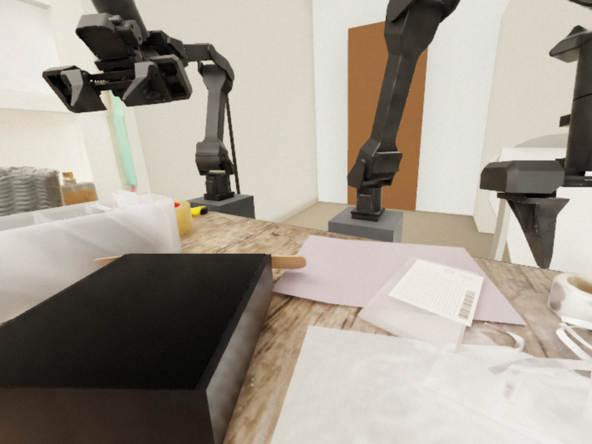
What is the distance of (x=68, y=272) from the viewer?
32.1 cm

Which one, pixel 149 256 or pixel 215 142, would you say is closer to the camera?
pixel 149 256

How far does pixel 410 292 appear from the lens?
267 millimetres

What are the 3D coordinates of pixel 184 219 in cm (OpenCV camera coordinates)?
(-19.8, -0.9, 49.1)

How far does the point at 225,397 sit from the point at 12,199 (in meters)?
0.410

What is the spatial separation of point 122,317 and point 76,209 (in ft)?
0.851

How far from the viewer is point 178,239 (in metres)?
0.414

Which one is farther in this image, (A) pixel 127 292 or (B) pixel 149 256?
(B) pixel 149 256

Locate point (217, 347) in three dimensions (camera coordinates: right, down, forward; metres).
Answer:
(-0.045, 0.075, 0.166)

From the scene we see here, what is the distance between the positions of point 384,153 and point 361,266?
237 millimetres

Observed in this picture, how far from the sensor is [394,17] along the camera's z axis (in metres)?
0.345

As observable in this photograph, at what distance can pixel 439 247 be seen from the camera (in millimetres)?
381

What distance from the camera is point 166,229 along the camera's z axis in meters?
0.397

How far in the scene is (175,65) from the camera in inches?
15.24

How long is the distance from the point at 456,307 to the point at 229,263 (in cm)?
23.0

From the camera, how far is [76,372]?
15.8cm

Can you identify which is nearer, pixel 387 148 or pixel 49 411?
pixel 49 411

